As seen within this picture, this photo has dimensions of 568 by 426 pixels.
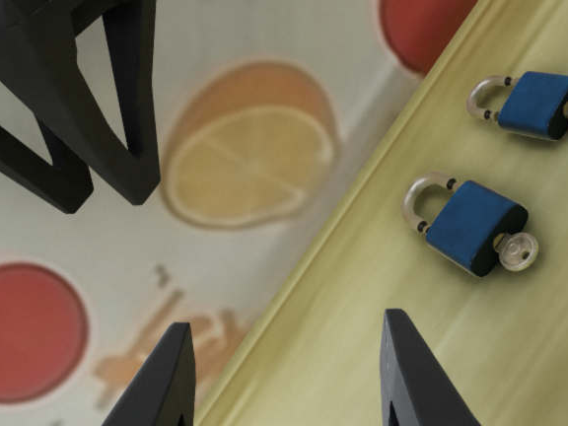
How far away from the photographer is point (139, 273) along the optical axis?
36.9 cm

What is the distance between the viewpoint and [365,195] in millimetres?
409

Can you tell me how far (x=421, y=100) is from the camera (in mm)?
415

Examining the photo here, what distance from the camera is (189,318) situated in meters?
0.393

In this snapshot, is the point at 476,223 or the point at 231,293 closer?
the point at 476,223

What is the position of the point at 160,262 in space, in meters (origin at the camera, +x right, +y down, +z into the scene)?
(-0.058, 0.023, 0.373)

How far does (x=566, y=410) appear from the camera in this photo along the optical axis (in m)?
0.268

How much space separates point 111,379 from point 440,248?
0.167 meters

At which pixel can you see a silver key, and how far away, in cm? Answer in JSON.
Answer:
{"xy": [513, 256], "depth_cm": 30.8}

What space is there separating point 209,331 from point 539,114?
0.644 feet

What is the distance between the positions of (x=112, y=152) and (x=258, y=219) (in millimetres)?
164

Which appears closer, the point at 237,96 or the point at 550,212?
the point at 550,212

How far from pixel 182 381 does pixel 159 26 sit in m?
0.240

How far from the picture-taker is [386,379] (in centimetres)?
12.9

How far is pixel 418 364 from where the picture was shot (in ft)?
0.368

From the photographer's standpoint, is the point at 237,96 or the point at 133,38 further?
the point at 237,96

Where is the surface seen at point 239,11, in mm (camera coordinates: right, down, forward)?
(-20, -90, 353)

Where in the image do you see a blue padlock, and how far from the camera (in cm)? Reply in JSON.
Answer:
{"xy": [482, 230], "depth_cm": 31.8}

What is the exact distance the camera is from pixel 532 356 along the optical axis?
0.288 meters
